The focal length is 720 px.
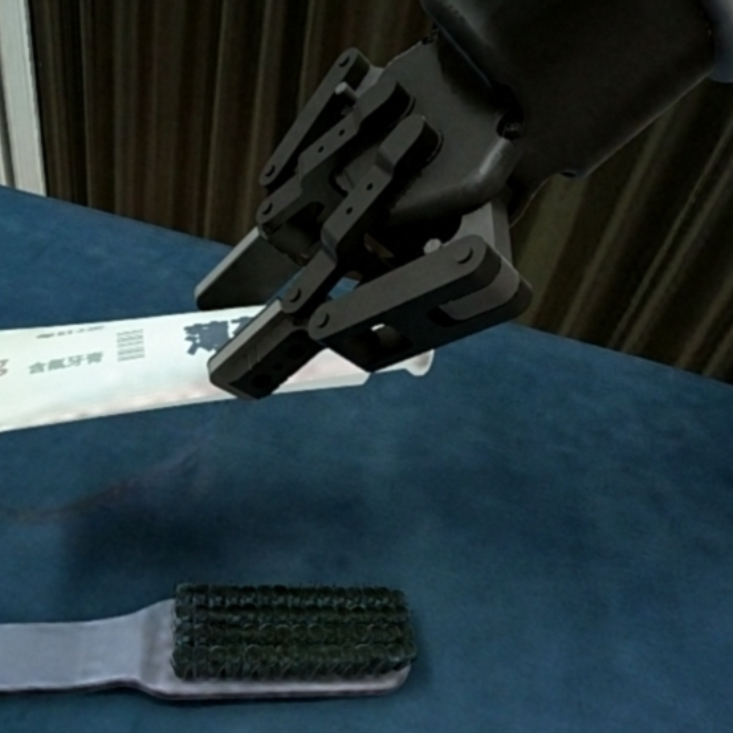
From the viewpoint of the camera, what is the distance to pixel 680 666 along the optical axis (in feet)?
1.04

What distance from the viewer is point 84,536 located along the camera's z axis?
304 mm

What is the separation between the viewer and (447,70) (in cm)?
21.8

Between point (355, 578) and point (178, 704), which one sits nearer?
point (178, 704)

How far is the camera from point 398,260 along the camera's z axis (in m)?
0.23

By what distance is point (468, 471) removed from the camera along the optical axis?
382mm

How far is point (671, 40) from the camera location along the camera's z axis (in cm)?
17.9

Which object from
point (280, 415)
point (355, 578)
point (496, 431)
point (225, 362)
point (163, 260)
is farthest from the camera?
point (163, 260)

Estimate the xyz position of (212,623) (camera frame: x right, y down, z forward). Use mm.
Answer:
(-57, 95, 263)

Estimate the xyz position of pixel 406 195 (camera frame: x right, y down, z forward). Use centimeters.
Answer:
(1.1, -4.9, 20.6)

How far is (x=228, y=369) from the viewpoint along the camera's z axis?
0.772 feet

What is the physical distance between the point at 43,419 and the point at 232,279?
0.263 feet

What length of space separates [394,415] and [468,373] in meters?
0.07

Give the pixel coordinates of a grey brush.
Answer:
[357, 623]

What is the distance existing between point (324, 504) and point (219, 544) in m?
0.06

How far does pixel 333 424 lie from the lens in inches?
15.25

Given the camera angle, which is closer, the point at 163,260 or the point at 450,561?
the point at 450,561

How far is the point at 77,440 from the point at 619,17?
11.34 inches
